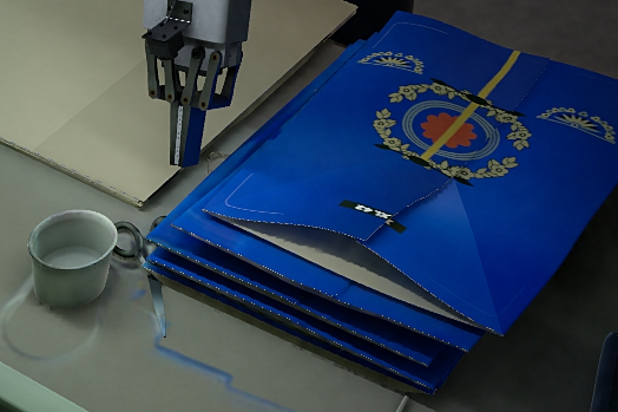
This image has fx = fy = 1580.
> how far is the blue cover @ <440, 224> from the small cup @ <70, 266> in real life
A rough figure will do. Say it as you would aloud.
Thirty-three centimetres.
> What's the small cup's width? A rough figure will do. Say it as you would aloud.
Seven centimetres.
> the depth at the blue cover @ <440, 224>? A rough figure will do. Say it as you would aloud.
One hundred thirty-five centimetres.
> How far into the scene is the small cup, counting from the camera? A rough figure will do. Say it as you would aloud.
One hundred forty-two centimetres.
